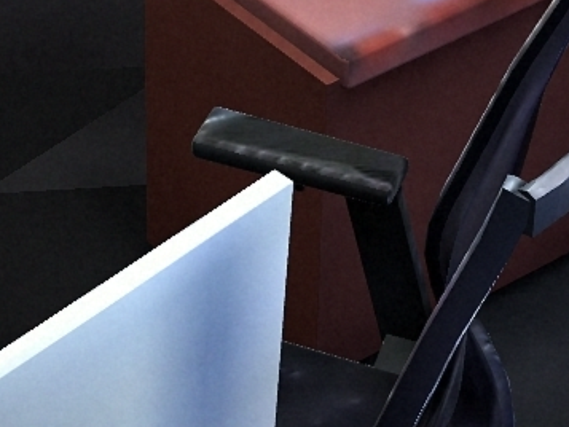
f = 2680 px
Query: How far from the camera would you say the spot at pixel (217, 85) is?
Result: about 3.52 metres
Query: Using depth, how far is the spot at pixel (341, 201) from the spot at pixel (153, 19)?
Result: about 0.38 metres
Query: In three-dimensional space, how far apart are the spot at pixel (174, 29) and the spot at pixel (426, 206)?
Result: about 0.41 metres
